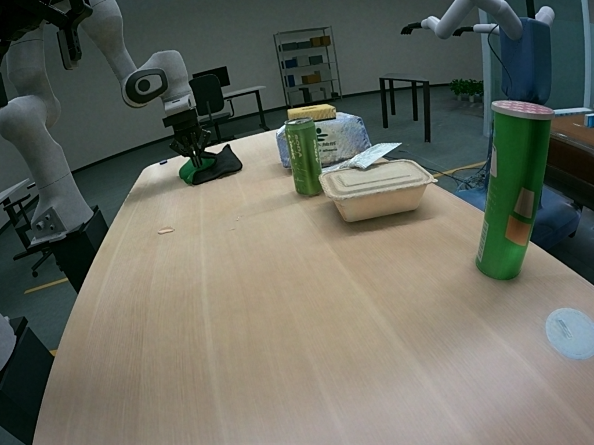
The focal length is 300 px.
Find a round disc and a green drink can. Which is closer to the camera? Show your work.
Round disc: at (566, 339), depth: about 21.0 cm
Green drink can: at (304, 132), depth: about 53.1 cm
Depths: 21.0 < 53.1
Closer: round disc
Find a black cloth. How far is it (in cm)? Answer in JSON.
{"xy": [227, 160], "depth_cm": 83.4}
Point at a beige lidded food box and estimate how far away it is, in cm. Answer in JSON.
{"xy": [381, 203], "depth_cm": 46.1}
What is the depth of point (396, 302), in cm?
32.0
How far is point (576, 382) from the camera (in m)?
0.168
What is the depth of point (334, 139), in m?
0.692
